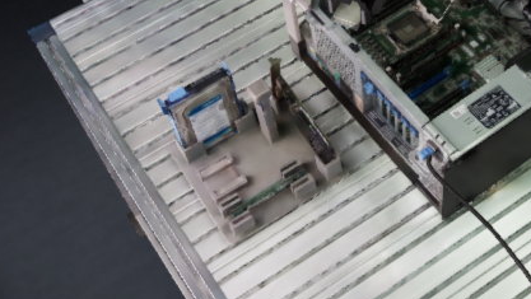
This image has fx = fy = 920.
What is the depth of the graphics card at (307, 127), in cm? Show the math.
Physical span ≈ 17.7 cm
Edges: (271, 67), (328, 162)
Span in pixels = √((328 - 271)² + (162 - 67)²) = 111 px
Depth = focal length × physical span / span in pixels = 920 × 17.7 / 111 = 146.7 cm
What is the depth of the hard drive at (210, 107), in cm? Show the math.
Physical span ≈ 11.2 cm
Edges: (173, 129), (236, 93)
Span in pixels = √((236 - 173)² + (129 - 93)²) = 73 px
Depth = focal length × physical span / span in pixels = 920 × 11.2 / 73 = 141.2 cm
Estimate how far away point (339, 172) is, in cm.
146.1
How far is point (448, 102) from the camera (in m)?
1.51
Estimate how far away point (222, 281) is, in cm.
138.7
